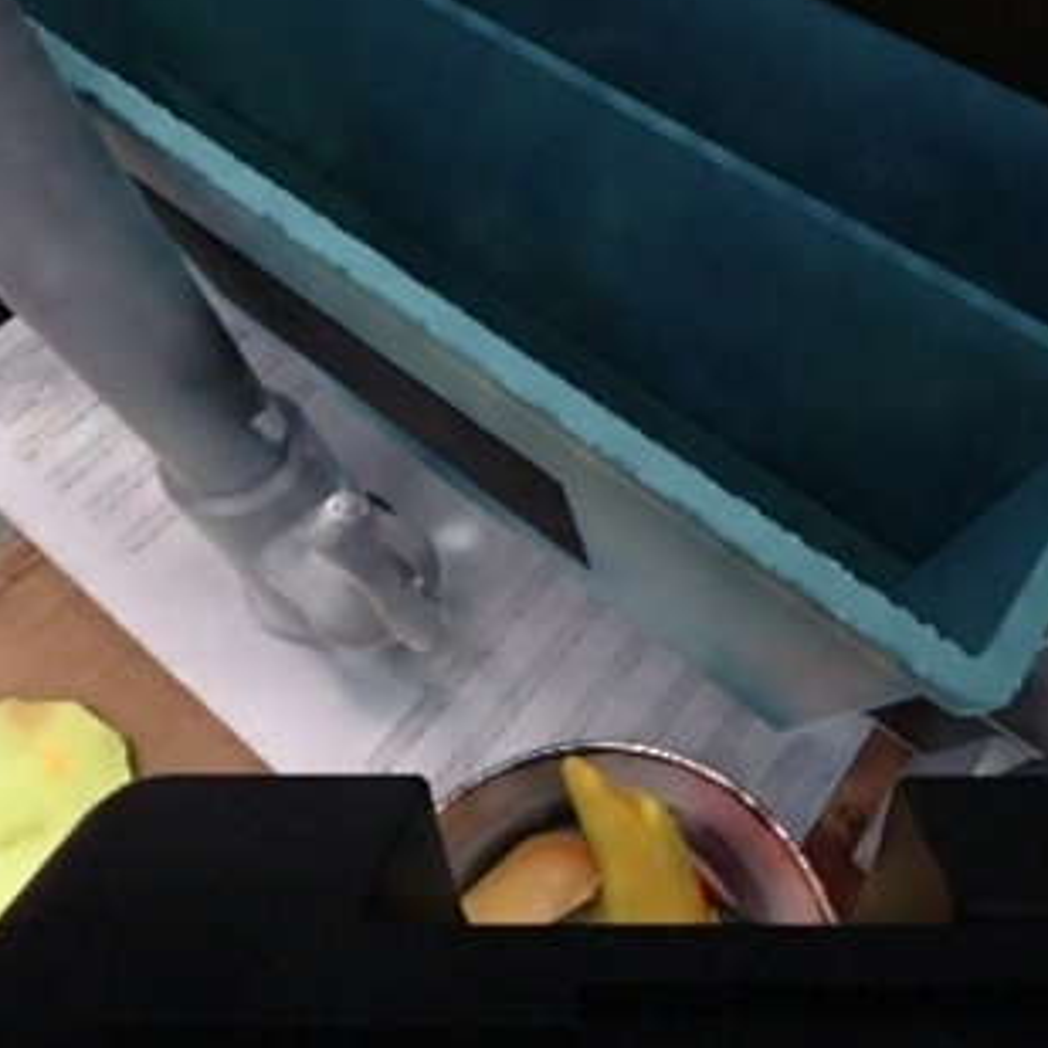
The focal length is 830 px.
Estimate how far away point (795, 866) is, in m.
0.161
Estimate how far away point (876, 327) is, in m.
0.116
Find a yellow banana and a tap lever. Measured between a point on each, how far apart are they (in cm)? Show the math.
Yellow banana: at (646, 886), depth ≈ 14.4 cm
Tap lever: at (378, 591), depth ≈ 18.5 cm
Difference across the image ≈ 7.5 cm
Depth difference = 18.5 - 14.4 = 4.1 cm
Straight-line distance = sqrt(difference across the image^2 + depth difference^2) = sqrt(7.5^2 + 4.1^2) = 8.5 cm
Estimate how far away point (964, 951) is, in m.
0.038
